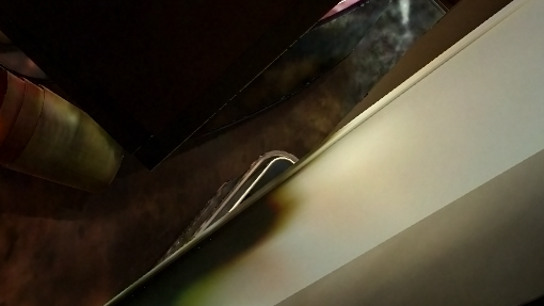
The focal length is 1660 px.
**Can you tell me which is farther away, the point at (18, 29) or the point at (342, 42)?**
point at (342, 42)

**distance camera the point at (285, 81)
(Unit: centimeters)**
149

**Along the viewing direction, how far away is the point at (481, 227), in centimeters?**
67

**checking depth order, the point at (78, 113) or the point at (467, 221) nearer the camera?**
point at (467, 221)

